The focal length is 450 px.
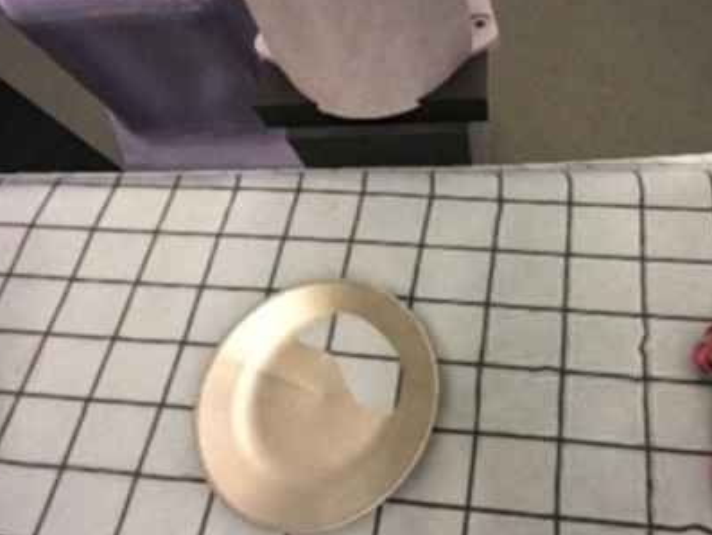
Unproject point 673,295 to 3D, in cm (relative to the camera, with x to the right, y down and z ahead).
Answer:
(19.2, 1.7, 22.9)

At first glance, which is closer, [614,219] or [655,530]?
[655,530]

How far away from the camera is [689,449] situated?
19.7 centimetres

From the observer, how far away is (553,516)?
0.209 meters

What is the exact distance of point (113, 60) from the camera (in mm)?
530

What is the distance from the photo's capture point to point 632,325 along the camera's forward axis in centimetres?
23.1

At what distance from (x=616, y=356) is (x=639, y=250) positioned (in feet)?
0.235

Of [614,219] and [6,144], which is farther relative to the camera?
[6,144]

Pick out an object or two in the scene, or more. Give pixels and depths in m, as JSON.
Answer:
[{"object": "plate", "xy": [289, 458], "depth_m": 0.270}]

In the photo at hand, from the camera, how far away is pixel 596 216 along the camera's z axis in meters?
0.265

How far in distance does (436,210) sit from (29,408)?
274 mm

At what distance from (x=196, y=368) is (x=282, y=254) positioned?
8.6 centimetres

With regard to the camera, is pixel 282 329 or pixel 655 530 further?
pixel 282 329

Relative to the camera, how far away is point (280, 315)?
303 millimetres

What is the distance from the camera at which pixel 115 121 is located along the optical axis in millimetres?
648

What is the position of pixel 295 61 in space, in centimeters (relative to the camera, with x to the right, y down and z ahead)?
(-3.2, -13.9, 33.5)

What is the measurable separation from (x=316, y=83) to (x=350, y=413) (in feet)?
0.723

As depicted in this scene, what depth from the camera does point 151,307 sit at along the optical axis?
13.50 inches
